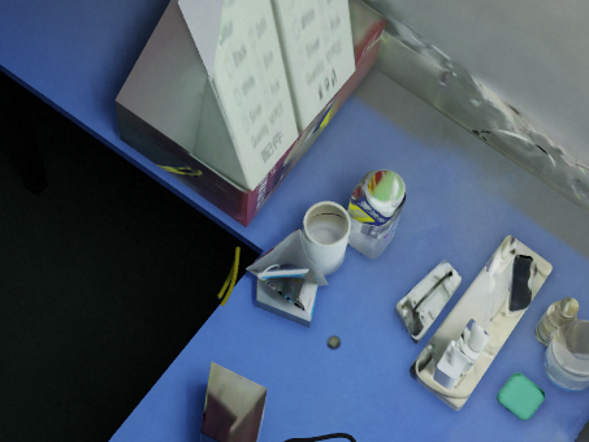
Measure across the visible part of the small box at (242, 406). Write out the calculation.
Real size ≈ 6.7 cm
Opposite edges: (205, 401), (265, 410)
Apparent size = √((265 − 205)² + (410 − 401)²) = 61 px
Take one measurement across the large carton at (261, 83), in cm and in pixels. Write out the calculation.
Real size ≈ 24.4 cm
Opposite edges: (162, 14), (324, 127)
Apparent size = √((324 − 162)² + (127 − 14)²) = 198 px
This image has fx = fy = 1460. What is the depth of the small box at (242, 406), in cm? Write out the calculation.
Depth = focal length × real size ÷ apparent size = 1460 × 6.7 ÷ 61 = 160.4 cm
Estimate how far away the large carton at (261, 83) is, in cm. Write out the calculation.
Depth = focal length × real size ÷ apparent size = 1460 × 24.4 ÷ 198 = 179.9 cm
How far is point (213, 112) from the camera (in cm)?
176.3
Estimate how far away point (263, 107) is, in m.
1.766
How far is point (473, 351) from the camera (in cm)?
169.3
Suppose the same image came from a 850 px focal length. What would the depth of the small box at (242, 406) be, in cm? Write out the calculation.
Depth = focal length × real size ÷ apparent size = 850 × 6.7 ÷ 61 = 93.4 cm
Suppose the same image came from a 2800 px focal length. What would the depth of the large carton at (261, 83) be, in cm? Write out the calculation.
Depth = focal length × real size ÷ apparent size = 2800 × 24.4 ÷ 198 = 345.1 cm
